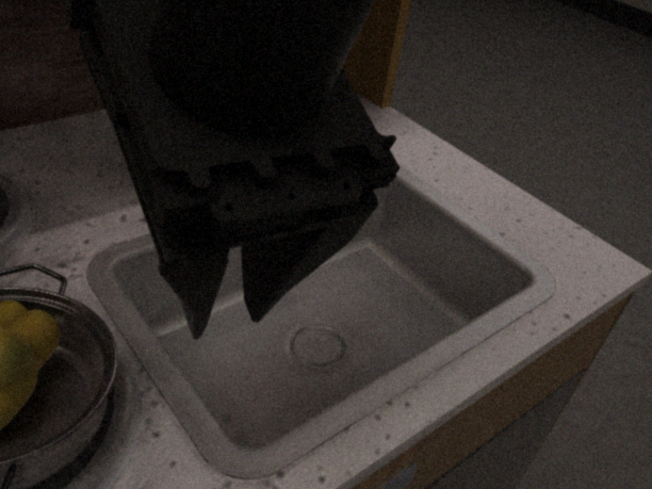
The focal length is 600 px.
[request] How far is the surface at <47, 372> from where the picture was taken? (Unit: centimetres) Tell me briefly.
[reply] Around 29.2 centimeters.
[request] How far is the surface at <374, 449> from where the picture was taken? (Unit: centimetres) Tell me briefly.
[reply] Around 29.1 centimeters.
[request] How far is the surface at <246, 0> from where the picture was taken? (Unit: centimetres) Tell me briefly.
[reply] Around 13.8 centimeters.
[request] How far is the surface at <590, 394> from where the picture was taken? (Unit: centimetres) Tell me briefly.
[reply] Around 113.6 centimeters.
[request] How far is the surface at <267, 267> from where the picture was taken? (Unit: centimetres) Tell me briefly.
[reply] Around 23.7 centimeters.
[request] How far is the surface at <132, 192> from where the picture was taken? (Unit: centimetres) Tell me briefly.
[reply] Around 42.9 centimeters.
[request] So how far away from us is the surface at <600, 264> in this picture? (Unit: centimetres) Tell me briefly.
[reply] I'd estimate 42.7 centimeters.
